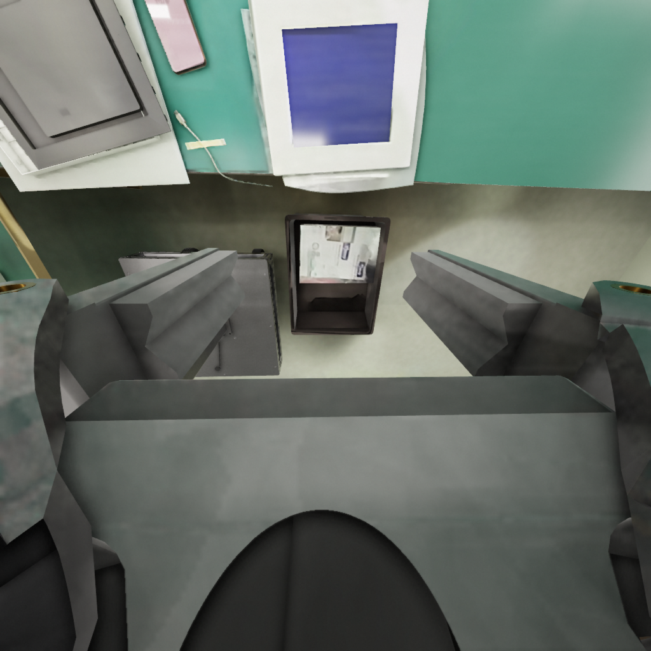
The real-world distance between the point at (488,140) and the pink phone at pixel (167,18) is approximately 66 centimeters.
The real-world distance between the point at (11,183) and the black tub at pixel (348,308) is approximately 173 centimeters.
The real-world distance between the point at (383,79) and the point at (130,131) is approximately 50 centimeters.
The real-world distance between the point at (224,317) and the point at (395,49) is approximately 61 centimeters.
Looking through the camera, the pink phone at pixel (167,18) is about 38 centimeters away.
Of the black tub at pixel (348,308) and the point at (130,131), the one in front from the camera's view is the point at (130,131).
